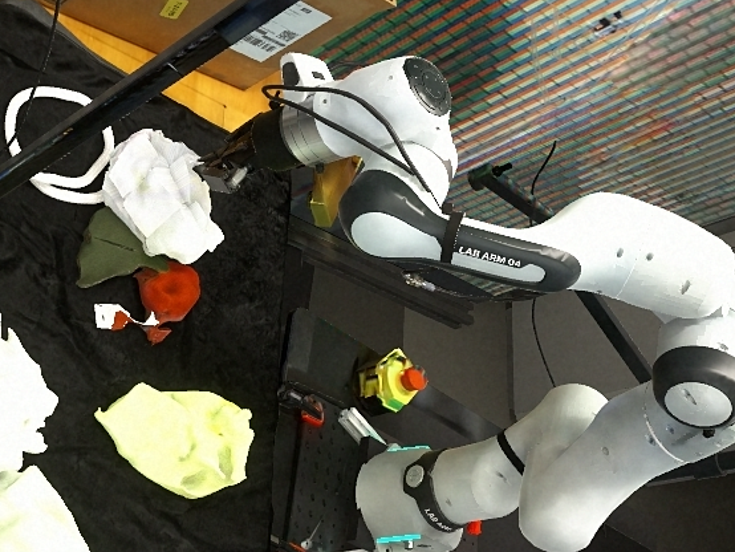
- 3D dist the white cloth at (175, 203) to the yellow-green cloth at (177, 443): 1 ft.
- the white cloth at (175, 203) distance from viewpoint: 4 ft.
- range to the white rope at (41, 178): 4 ft.
